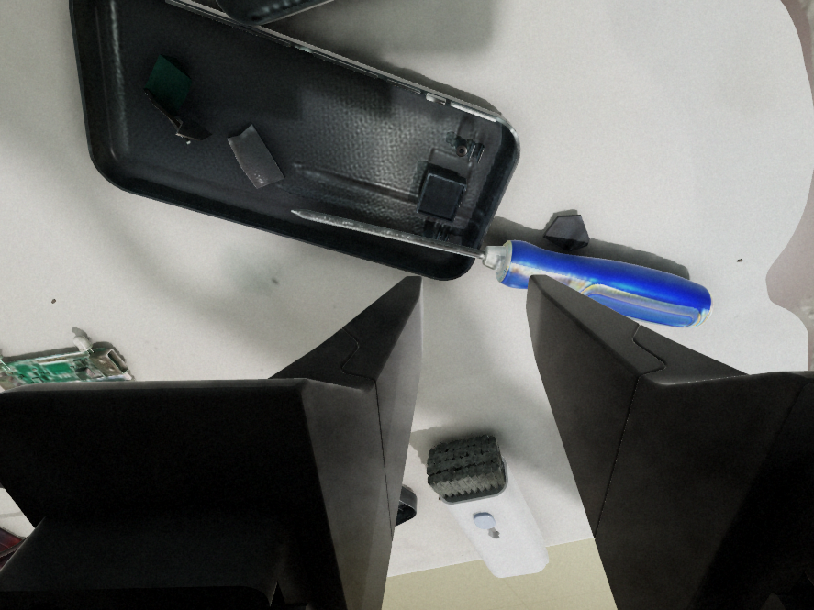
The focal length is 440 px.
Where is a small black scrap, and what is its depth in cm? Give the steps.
Position in the image: (564, 236)
Endpoints: (547, 239), (585, 226)
Span in pixels = √((585 - 547)² + (239 - 226)²) = 40 px
Real span ≈ 1.6 cm
Distance = focal length · real span / span in pixels = 440 · 1.6 / 40 = 17.6 cm
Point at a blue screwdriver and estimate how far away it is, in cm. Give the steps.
Position in the image: (666, 293)
Endpoints: (302, 209), (712, 311)
Span in pixels = √((712 - 302)² + (311 - 209)²) = 422 px
Real span ≈ 16.6 cm
Distance = focal length · real span / span in pixels = 440 · 16.6 / 422 = 17.3 cm
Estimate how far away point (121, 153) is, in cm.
15.9
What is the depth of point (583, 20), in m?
0.136
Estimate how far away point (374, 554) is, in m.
0.064
